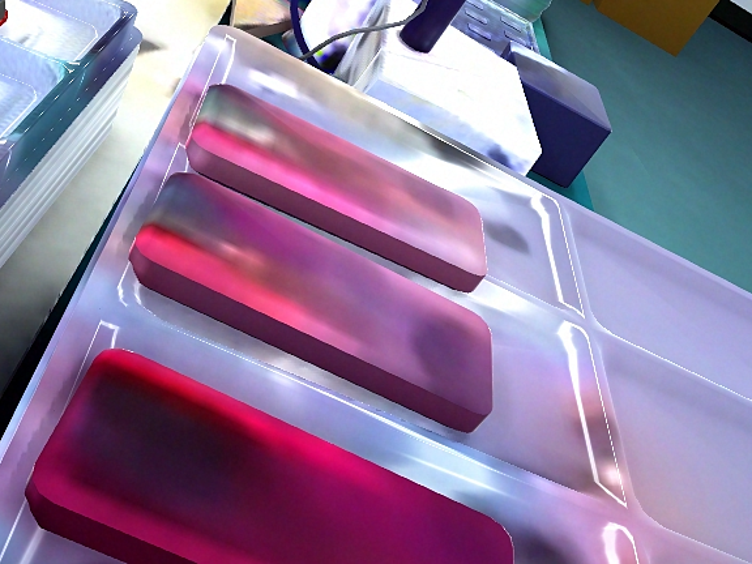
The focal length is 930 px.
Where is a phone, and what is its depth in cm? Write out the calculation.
Location: (268, 280)
Edge pixels: (146, 218), (493, 391)
Size in the image = √((493 - 146)² + (391 - 218)²) = 388 px
Physical size ≈ 11.5 cm
Distance = focal length × physical size / size in the image = 930 × 11.5 / 388 = 27.6 cm
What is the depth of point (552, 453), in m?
0.30
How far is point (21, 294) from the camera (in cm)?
45.5
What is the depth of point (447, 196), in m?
0.37
